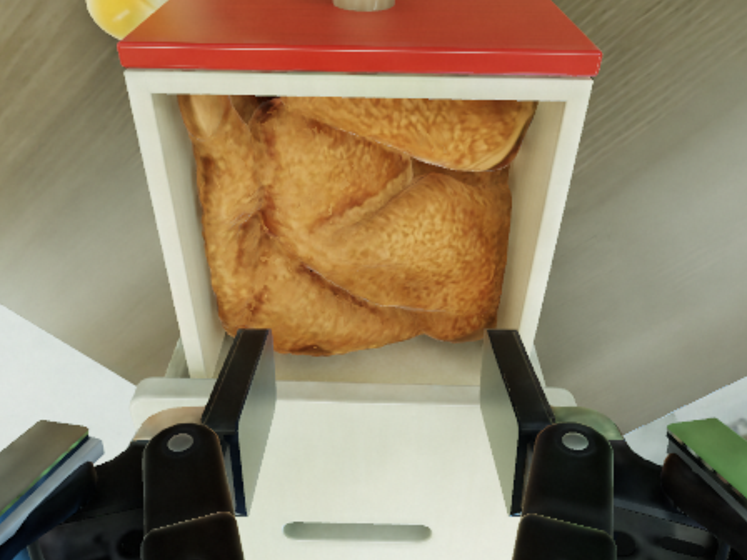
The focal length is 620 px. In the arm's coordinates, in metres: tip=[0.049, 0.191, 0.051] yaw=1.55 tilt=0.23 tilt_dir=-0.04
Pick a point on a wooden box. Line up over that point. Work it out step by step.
Wooden box: pixel (165, 54)
Where the gripper would land: (378, 208)
Error right in the picture ≈ -0.050 m
Error up in the picture ≈ 0.059 m
Picture right, in the arm's axes = (cos(yaw), sin(yaw)) = (cos(1.55), sin(1.55)) = (0.021, 1.000)
Picture up, in the arm's axes = (-sin(yaw), cos(yaw)) = (-1.000, 0.021)
Move = error right × picture right + error up × picture up = -0.050 × (0.021, 1.000) + 0.059 × (-1.000, 0.021) = (-0.060, -0.049) m
Target = tip + move = (0.049, 0.191) + (-0.060, -0.049) = (-0.011, 0.142) m
Distance to move = √((-0.060)² + (-0.049)²) = 0.077 m
Lined up already (within 0.02 m)? 0.077 ≥ 0.02, so no
